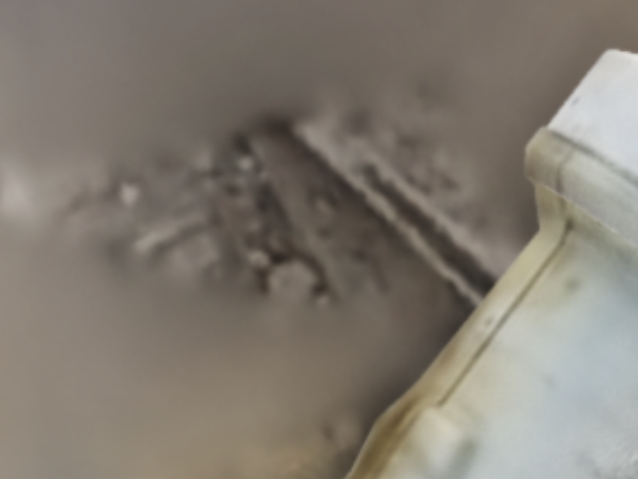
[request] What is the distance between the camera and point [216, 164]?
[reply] About 91.6 cm
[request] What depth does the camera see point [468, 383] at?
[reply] About 86.5 cm
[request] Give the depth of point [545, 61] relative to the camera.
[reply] About 91.9 cm
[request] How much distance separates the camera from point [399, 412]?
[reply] About 87.1 cm
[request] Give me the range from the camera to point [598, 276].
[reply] About 86.3 cm
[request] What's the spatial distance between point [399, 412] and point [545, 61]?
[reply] About 8.3 cm
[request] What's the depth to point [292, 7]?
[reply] About 92.4 cm
